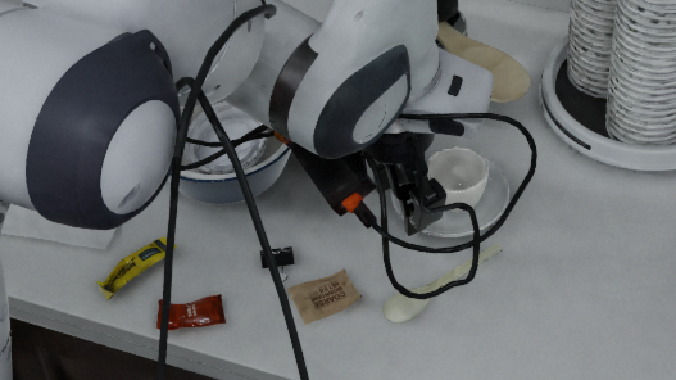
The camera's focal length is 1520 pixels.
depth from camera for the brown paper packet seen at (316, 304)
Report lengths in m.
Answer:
roughly 1.49 m
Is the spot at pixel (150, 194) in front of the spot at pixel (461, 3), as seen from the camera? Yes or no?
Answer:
yes
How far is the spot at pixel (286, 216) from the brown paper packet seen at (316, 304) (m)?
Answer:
roughly 0.13 m
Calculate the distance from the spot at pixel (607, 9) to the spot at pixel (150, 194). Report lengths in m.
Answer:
roughly 0.81 m
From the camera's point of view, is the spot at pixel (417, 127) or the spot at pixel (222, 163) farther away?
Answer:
the spot at pixel (222, 163)
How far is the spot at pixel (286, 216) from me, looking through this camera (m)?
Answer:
roughly 1.58 m
